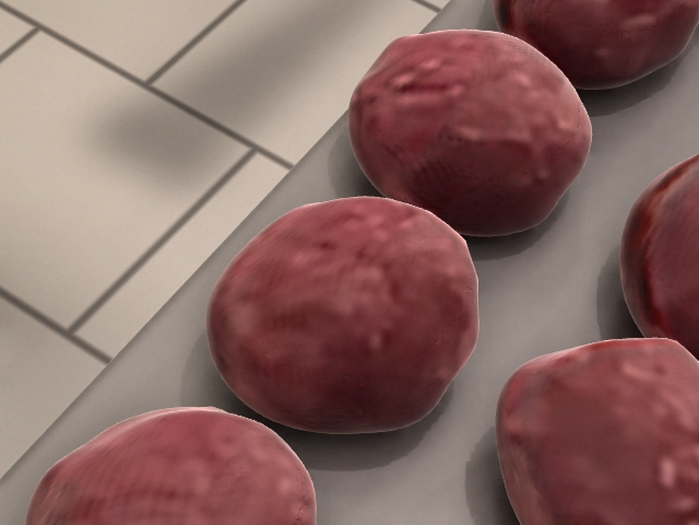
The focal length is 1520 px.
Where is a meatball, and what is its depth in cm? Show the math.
Pixel: (496, 159)
Edges: (364, 75), (575, 178)
Apparent size = √((575 − 364)² + (178 − 75)²) = 235 px
Physical size ≈ 6.9 cm
Depth = focal length × physical size ÷ apparent size = 1520 × 6.9 ÷ 235 = 44.6 cm
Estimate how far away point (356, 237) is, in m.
0.390
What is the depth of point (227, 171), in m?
1.650
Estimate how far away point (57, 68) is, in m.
1.734
